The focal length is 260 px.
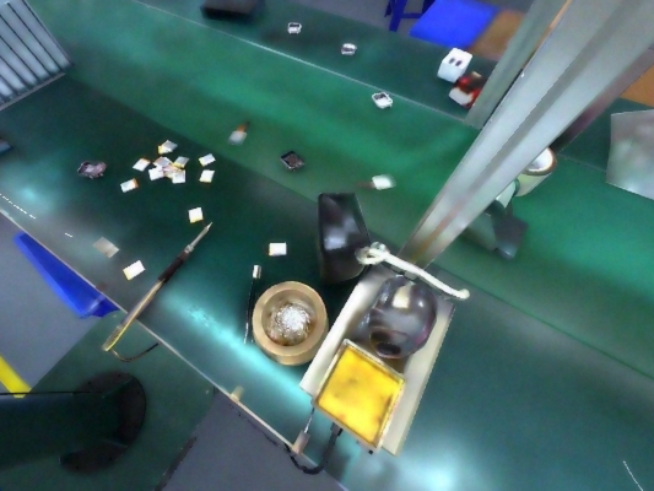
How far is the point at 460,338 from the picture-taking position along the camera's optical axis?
38.5 cm

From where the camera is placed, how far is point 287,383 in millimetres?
344

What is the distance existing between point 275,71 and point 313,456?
2.600 ft

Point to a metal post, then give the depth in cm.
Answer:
[541, 117], 18.6 cm

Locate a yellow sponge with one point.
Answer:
(362,394)

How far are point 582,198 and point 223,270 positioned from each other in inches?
25.86

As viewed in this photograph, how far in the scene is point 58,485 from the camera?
2.156 feet

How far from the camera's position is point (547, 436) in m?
0.337

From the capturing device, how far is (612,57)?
0.148 meters

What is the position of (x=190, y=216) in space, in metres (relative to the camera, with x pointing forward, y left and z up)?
(0.450, 0.244, 0.052)

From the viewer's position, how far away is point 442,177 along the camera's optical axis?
20.65 inches

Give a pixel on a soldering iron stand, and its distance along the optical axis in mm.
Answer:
(396,314), 220 mm

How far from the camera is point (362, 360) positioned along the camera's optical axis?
259mm

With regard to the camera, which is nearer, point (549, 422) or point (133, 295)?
point (549, 422)

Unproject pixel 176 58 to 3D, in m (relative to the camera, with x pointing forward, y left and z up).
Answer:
(0.681, 0.411, 0.505)

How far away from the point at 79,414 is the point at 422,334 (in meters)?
0.842

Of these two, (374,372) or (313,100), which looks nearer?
(374,372)

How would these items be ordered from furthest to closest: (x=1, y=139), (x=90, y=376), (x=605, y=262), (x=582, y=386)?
(x=90, y=376) > (x=1, y=139) > (x=605, y=262) > (x=582, y=386)

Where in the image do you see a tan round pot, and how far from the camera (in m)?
(288,338), 0.342 m

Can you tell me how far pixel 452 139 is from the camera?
0.575 metres

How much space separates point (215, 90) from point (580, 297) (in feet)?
2.717
